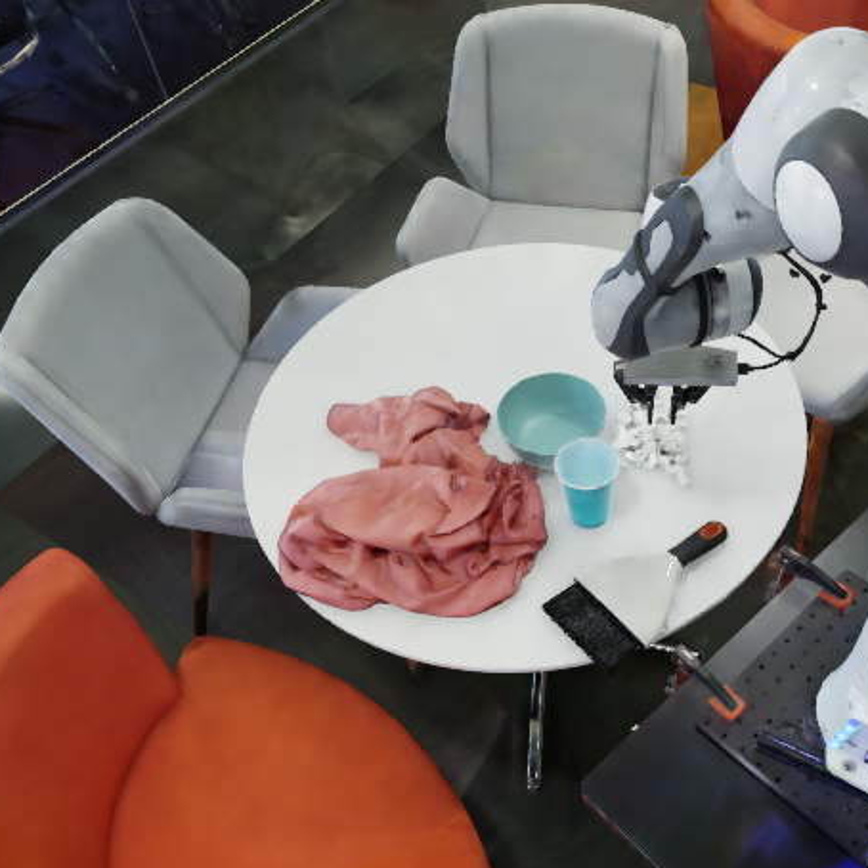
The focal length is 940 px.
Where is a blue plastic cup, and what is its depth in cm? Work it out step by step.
Position in the image: (585, 499)
Edge pixels: (587, 438), (587, 529)
Apparent size = 529 − 438 = 91 px
Physical size ≈ 13.6 cm
Distance from the camera = focal length × physical size ÷ apparent size = 940 × 13.6 ÷ 91 = 140.5 cm
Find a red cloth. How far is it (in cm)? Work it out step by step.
Position in the image: (433, 520)
Edge pixels: (334, 477), (537, 556)
Apparent size = √((537 − 334)² + (556 − 477)²) = 218 px
Physical size ≈ 32.5 cm
Distance from the camera = focal length × physical size ÷ apparent size = 940 × 32.5 ÷ 218 = 140.1 cm
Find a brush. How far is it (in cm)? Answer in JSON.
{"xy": [605, 614], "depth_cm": 129.0}
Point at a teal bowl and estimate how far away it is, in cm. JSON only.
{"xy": [536, 423], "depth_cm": 152.1}
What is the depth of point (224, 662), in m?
1.692
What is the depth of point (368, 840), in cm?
147.6
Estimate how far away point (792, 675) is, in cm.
113.5
